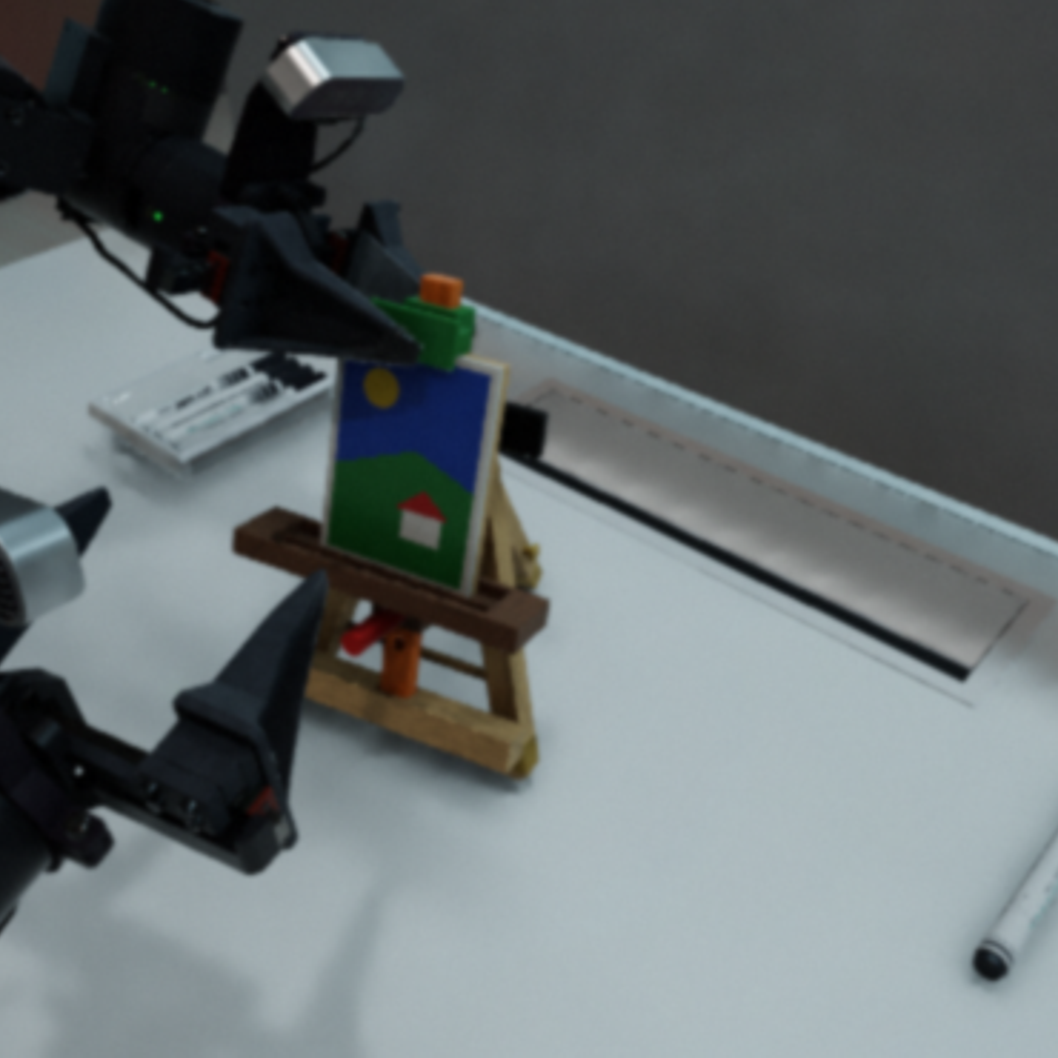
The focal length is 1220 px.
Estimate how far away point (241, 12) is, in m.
1.016
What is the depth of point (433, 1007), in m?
0.515
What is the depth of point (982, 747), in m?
0.636
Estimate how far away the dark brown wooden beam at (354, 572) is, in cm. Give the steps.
Actual size ≈ 15.3 cm
Endpoints: (234, 531), (537, 634)
Size in pixels = √((537 - 234)² + (634 - 531)²) = 320 px
Depth = focal length × actual size / size in pixels = 1220 × 15.3 / 320 = 58.3 cm
